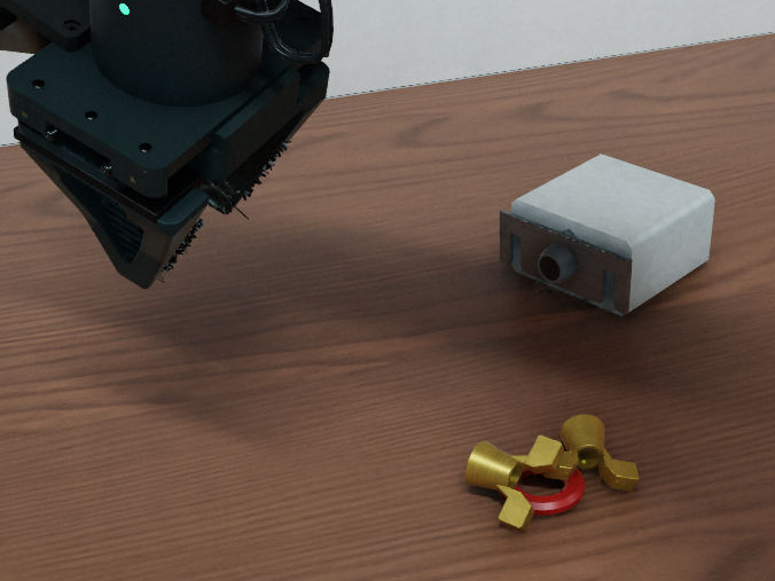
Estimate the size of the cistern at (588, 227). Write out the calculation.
Actual size ~ 11.1 cm
Edges: (512, 202), (700, 264)
Size in pixels = sqrt((700 - 512)**2 + (264 - 202)**2) = 198 px
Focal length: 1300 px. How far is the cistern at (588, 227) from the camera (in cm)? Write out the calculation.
Distance = focal length * actual size / size in pixels = 1300 * 11.1 / 198 = 72.9 cm
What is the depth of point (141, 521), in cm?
56.8
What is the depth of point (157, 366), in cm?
67.0
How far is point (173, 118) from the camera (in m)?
0.42
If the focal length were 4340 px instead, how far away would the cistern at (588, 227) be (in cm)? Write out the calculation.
Distance = focal length * actual size / size in pixels = 4340 * 11.1 / 198 = 243.3 cm
